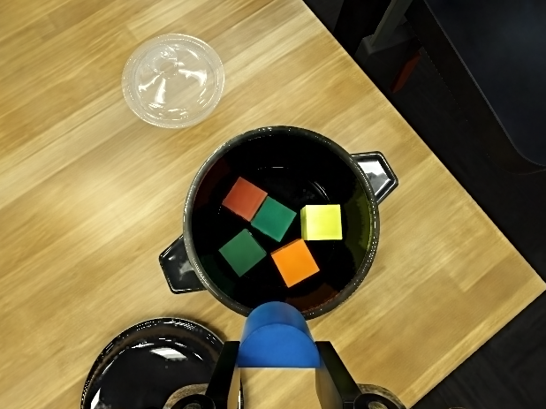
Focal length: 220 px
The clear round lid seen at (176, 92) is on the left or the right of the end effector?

The answer is left.

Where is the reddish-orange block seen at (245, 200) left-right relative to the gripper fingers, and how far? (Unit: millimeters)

From here, 21 mm left.

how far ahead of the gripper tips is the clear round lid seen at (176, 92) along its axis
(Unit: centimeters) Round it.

About 7 cm.

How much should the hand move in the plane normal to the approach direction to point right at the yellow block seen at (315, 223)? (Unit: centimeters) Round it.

The in-plane displacement from the gripper axis to the yellow block seen at (315, 223) amounts to 3 cm right and 7 cm up.

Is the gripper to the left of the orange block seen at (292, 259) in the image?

yes

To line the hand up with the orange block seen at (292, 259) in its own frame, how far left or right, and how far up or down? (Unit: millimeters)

Move the gripper 14 mm right and 41 mm up.

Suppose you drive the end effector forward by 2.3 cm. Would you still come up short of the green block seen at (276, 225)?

yes

